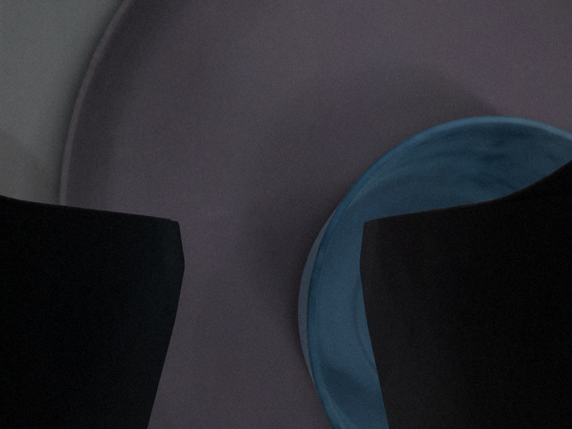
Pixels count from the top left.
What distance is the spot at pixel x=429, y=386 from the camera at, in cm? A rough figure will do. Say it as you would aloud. Seven centimetres.
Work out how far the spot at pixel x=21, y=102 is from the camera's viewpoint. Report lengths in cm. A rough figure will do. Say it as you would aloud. Twenty centimetres.
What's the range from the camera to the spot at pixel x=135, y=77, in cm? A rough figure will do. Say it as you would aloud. Twenty-one centimetres.
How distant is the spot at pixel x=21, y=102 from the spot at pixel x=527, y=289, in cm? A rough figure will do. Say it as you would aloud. Twenty centimetres.
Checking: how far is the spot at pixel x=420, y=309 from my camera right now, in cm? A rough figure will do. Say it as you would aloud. Seven centimetres.
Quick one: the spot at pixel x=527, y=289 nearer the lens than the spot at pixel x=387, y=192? Yes.
